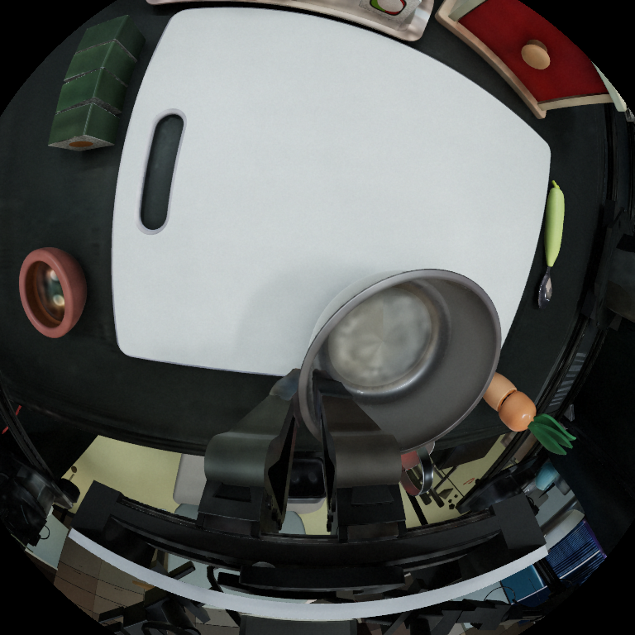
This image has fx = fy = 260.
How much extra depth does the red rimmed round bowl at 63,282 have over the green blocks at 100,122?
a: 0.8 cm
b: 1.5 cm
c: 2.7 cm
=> c: 2.7 cm
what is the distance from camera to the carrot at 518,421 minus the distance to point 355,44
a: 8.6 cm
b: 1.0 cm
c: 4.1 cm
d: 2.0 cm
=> a: 8.6 cm
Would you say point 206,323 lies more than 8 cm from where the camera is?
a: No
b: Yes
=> b: Yes
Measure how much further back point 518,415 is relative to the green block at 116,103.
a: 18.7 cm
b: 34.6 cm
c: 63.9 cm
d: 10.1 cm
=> d: 10.1 cm
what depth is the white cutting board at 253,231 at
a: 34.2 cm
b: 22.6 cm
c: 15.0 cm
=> c: 15.0 cm
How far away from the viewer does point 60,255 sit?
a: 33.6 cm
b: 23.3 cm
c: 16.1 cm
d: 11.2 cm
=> d: 11.2 cm
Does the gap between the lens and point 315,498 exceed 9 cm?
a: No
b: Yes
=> b: Yes
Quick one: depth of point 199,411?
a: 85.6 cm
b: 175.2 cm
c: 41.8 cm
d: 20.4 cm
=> d: 20.4 cm
